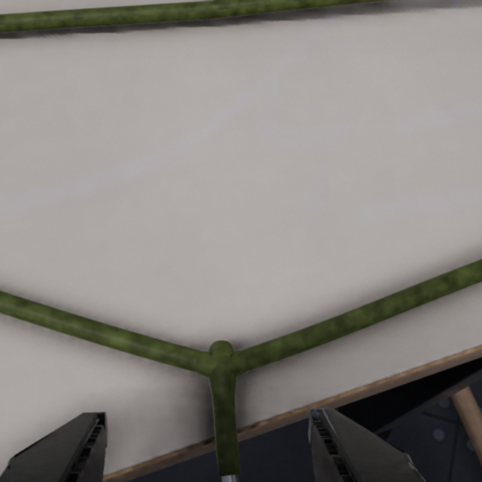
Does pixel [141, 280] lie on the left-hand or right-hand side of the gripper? left
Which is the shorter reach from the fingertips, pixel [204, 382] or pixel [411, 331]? pixel [204, 382]
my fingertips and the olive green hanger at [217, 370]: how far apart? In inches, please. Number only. 0.8
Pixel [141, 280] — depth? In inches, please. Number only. 5.3
